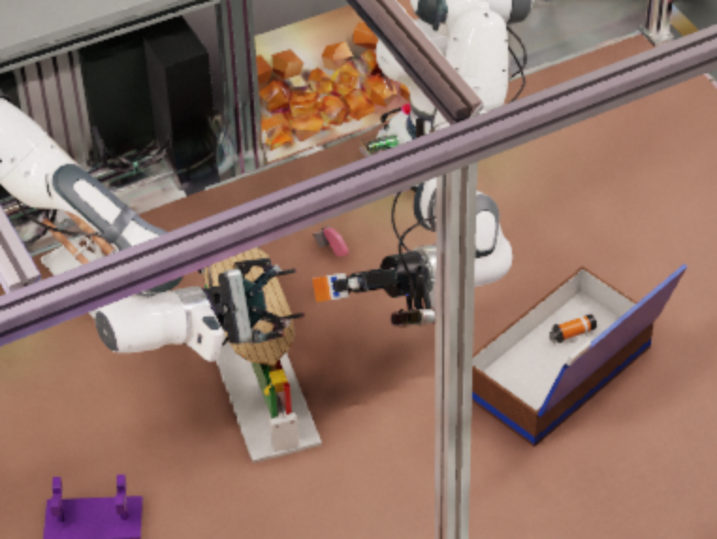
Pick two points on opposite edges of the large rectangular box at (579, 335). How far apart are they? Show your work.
Real size ≈ 19.9 cm
Edges: (545, 295), (615, 376)
Size in the image = √((615 − 545)² + (376 − 295)²) = 107 px
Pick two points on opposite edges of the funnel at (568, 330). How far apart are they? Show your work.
Real size ≈ 9.2 cm
Edges: (549, 336), (596, 322)
Size in the image = √((596 − 549)² + (336 − 322)²) = 49 px
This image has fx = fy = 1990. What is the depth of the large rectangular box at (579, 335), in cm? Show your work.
Depth = focal length × real size ÷ size in the image = 1990 × 19.9 ÷ 107 = 370.1 cm
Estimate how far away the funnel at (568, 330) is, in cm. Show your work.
Depth = focal length × real size ÷ size in the image = 1990 × 9.2 ÷ 49 = 373.6 cm
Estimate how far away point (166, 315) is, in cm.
323.7
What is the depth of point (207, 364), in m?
3.76
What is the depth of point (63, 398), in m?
3.71
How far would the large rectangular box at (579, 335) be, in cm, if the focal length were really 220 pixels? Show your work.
Depth = focal length × real size ÷ size in the image = 220 × 19.9 ÷ 107 = 40.9 cm
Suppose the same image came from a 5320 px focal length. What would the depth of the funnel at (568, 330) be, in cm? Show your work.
Depth = focal length × real size ÷ size in the image = 5320 × 9.2 ÷ 49 = 998.9 cm
